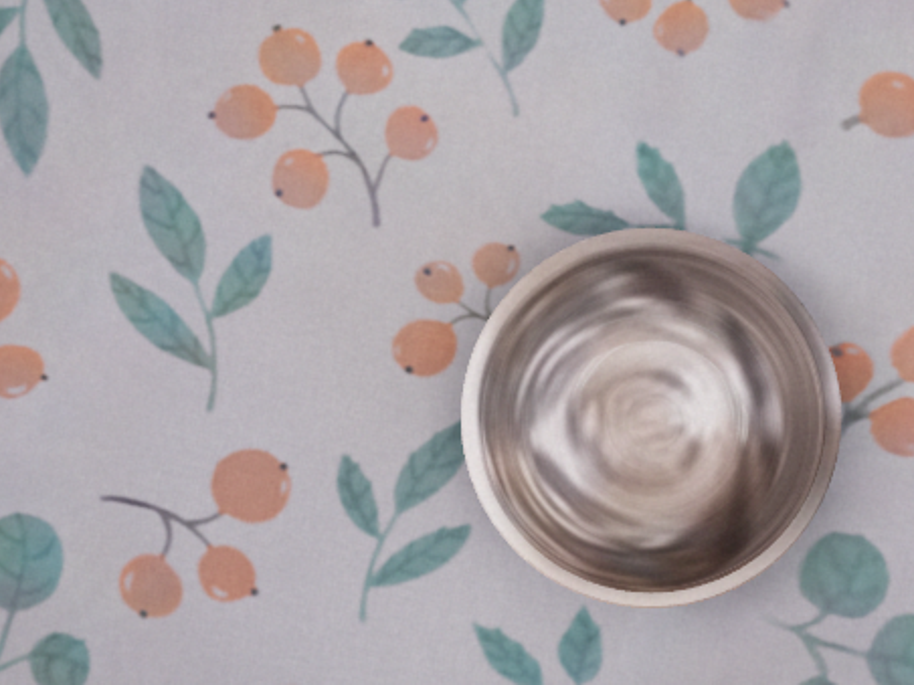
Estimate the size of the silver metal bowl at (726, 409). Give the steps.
Real size ~ 13.0 cm
Edges: (651, 228), (651, 607)
Size in the image = 607 - 228 = 379 px
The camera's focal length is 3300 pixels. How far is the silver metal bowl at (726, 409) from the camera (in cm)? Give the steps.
Depth = focal length * real size / size in the image = 3300 * 13.0 / 379 = 113.2 cm
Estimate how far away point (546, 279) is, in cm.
114.4
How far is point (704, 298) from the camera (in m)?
1.175
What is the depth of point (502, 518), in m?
1.135
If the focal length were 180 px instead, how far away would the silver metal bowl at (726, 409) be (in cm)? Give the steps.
Depth = focal length * real size / size in the image = 180 * 13.0 / 379 = 6.2 cm
